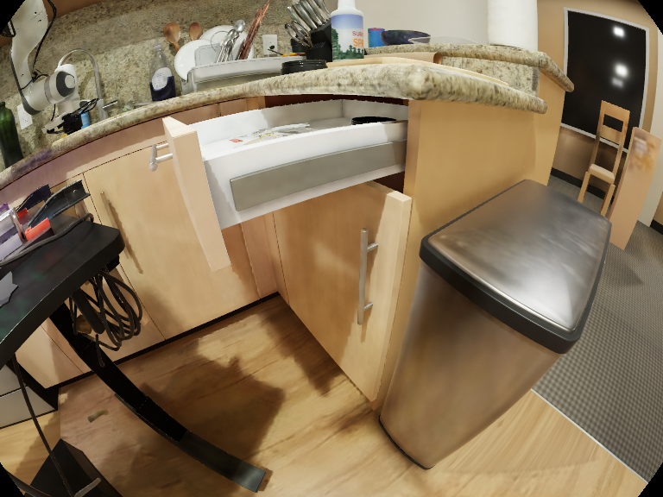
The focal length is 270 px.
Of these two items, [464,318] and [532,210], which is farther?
[532,210]

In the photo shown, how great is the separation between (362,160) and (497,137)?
32.1 centimetres

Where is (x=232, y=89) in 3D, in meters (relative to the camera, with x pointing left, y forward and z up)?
(0.255, 0.586, 0.410)

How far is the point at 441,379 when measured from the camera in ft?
1.197

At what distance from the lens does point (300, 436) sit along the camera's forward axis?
0.663 metres

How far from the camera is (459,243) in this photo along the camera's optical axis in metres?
0.316

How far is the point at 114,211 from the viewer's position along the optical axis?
1.849 ft

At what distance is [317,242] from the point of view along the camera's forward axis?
578 mm

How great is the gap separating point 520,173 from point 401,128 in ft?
1.568

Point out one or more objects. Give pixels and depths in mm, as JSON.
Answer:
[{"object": "metal trash can", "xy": [477, 325], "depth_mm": 277}, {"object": "dish soap bottle", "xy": [157, 73], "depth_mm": 784}, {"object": "cabinet door", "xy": [366, 223], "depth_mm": 408}]

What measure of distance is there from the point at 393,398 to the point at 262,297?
637 millimetres

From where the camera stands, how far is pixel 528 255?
0.286m

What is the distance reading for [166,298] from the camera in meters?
0.770

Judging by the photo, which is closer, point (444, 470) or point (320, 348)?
point (444, 470)

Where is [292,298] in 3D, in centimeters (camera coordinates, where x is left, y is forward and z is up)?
(13.4, 91.2, -17.2)

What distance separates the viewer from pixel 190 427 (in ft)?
2.149

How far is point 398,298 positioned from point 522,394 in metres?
0.252

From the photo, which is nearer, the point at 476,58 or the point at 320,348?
the point at 476,58
